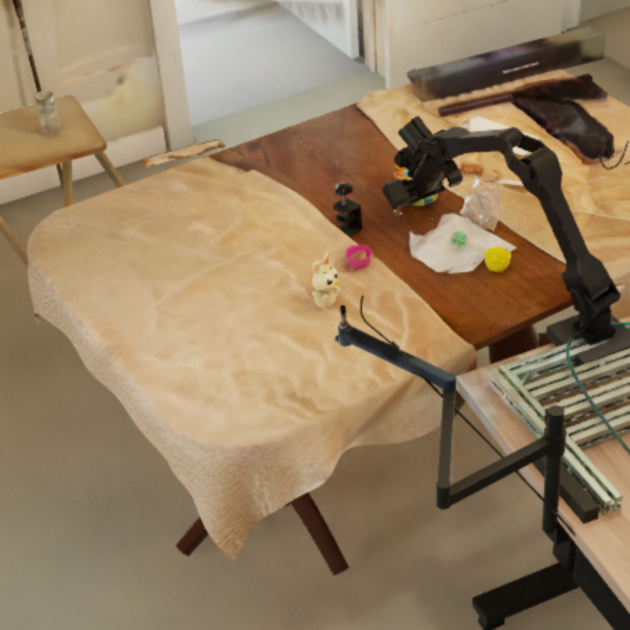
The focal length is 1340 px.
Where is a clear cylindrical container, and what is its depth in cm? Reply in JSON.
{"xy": [47, 116], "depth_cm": 359.9}
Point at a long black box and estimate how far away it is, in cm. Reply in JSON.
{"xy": [521, 58], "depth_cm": 361.9}
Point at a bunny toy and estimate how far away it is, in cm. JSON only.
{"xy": [328, 285], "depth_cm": 281.9}
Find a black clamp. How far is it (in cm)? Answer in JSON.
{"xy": [352, 217], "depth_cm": 308.4}
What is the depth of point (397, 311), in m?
2.85
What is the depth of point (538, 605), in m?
3.14
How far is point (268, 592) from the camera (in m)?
3.21
